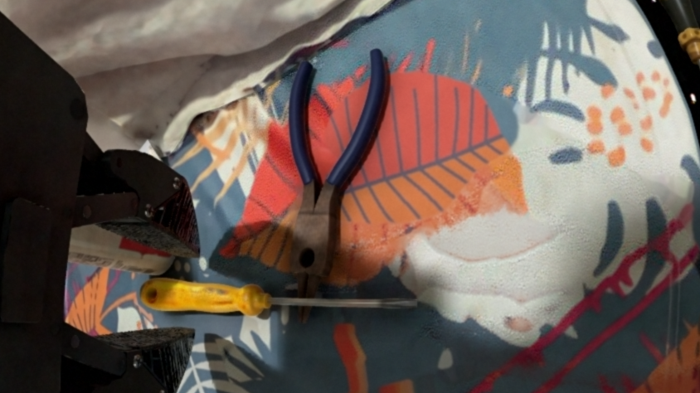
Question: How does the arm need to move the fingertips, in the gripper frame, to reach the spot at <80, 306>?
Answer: The fingertips will meet the spot at <80, 306> after a gripper-frame move of 136 mm left, 14 mm down and 74 mm forward.

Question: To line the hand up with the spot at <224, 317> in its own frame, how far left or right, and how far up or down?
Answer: In the gripper's own frame, pointing the fingers straight at the spot at <224, 317> calls for a shift of 17 mm right and 12 mm down.

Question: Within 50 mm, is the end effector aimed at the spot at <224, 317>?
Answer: yes

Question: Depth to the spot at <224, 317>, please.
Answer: In this image, the depth of the spot at <224, 317> is roughly 196 mm.

